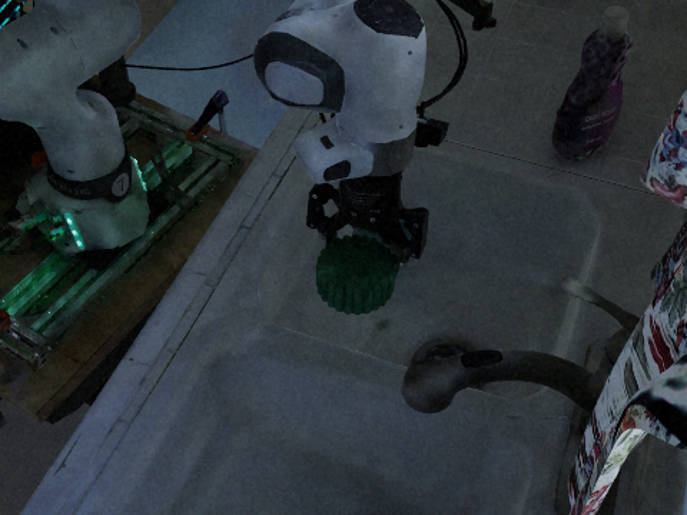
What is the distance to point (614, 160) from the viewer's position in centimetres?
135.5

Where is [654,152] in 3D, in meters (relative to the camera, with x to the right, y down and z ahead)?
(0.290, -0.098, 0.854)

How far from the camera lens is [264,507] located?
3.934 feet

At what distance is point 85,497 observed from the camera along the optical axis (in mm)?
996

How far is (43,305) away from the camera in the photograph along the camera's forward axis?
4.477 ft

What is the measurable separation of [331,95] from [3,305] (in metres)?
0.68

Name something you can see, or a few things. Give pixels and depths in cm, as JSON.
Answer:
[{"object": "faucet", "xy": [461, 371], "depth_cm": 86.8}, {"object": "green round scouring sponge", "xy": [354, 258], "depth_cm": 108.9}, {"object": "purple patterned bottle", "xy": [587, 122], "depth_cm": 128.6}]

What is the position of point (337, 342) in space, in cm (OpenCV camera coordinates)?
(-1.0, 13.0, 137.5)

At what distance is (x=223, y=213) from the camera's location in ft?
4.20

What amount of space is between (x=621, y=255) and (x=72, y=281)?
0.82m

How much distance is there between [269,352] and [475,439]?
0.28 metres

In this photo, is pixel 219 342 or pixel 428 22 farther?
pixel 428 22

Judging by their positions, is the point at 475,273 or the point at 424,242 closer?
the point at 424,242

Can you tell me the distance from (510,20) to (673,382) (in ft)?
4.17

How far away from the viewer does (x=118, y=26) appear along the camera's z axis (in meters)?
1.17

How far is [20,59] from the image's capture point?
42.76 inches

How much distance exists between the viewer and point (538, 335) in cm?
138.6

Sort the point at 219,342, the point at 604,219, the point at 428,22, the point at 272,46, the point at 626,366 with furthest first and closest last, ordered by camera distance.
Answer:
1. the point at 428,22
2. the point at 604,219
3. the point at 219,342
4. the point at 272,46
5. the point at 626,366
